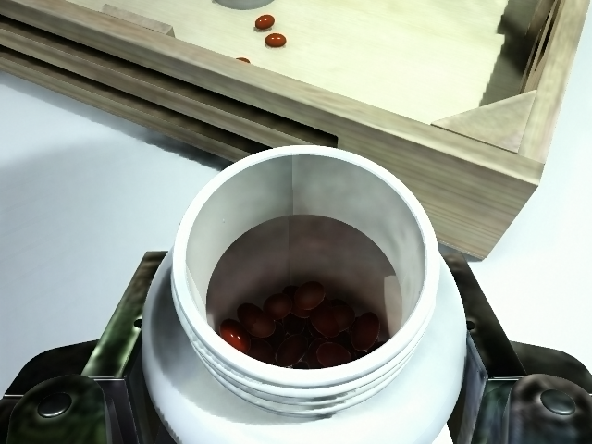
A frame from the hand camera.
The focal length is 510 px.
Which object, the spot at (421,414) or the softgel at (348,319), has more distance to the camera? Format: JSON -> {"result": "softgel at (348,319)"}
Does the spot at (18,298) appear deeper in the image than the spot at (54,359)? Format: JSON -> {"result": true}
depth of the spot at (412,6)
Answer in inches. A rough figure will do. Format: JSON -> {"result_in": 11}
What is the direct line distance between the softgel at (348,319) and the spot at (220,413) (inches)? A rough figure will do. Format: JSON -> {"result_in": 3}
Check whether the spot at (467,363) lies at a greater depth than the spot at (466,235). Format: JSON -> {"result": false}
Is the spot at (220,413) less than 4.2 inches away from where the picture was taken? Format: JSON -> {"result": true}
